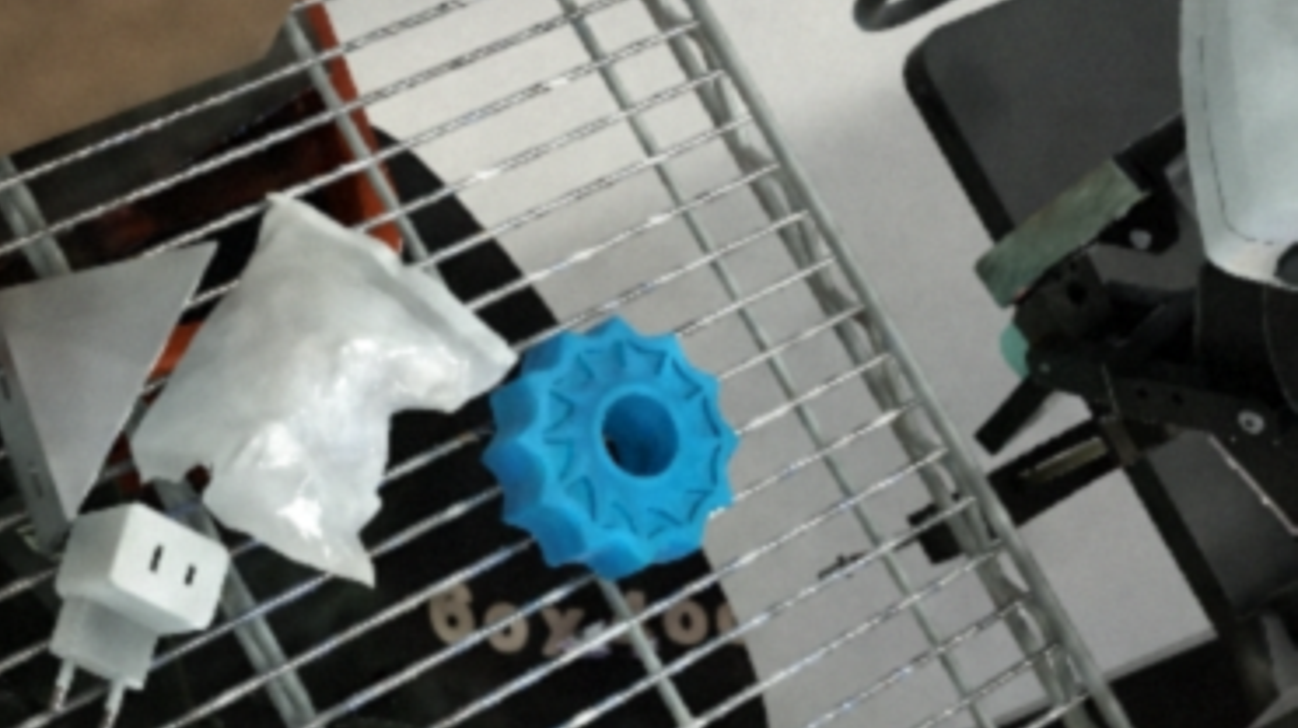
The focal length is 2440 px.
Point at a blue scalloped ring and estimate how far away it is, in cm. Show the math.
Location: (638, 404)
Edges: (566, 329), (654, 563)
Span in pixels = √((654 - 566)² + (563 - 329)²) = 250 px
Real span ≈ 8.1 cm
Distance from the camera = focal length × real span / span in pixels = 2440 × 8.1 / 250 = 79.1 cm
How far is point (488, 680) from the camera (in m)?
1.15
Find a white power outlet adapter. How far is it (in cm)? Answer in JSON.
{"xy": [117, 558], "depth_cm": 71.7}
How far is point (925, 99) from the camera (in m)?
0.87
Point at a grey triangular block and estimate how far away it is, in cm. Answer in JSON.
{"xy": [50, 393], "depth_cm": 72.9}
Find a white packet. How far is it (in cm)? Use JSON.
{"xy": [292, 348], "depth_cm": 76.6}
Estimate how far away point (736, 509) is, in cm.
165.5
